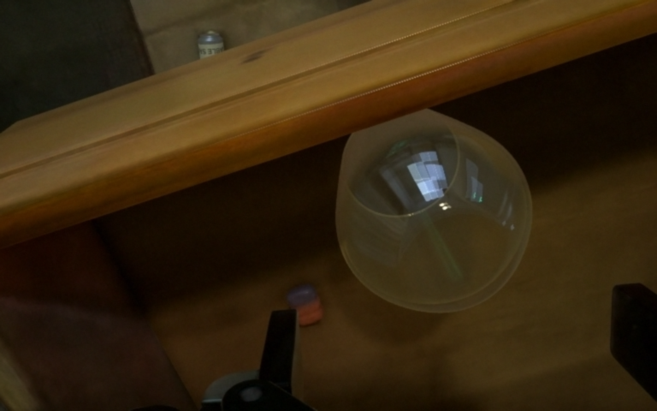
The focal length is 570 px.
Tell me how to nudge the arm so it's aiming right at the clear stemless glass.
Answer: Left 0.6 centimetres and up 0.7 centimetres.
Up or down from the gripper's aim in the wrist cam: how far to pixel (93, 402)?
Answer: Down 8.7 centimetres.
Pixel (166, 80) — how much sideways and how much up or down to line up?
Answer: Left 10.8 centimetres and up 6.0 centimetres.
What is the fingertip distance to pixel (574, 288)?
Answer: Around 24.4 centimetres.
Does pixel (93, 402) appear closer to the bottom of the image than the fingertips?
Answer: Yes.
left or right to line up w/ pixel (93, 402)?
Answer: Left.
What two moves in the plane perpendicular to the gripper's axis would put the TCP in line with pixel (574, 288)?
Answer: Right 13.0 centimetres and down 7.8 centimetres.
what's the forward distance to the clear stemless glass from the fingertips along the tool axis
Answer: Around 5.6 centimetres.
